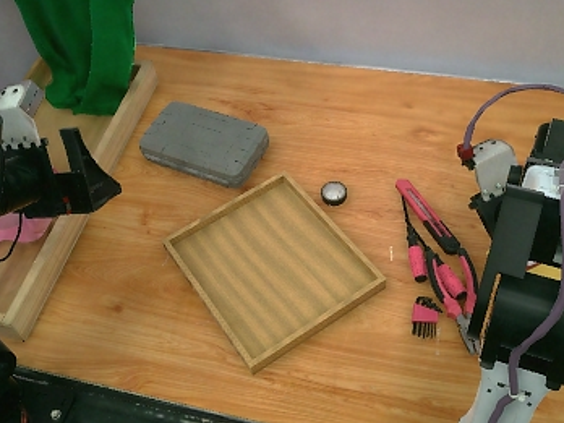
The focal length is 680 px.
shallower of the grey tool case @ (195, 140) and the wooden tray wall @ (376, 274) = the wooden tray wall
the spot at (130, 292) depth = 1023 millimeters
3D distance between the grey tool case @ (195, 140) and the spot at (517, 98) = 571 millimeters
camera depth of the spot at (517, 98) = 1201 millimeters
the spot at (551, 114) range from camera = 1170 millimeters
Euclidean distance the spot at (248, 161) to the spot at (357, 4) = 366 millimeters
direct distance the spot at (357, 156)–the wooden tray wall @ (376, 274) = 253 millimeters
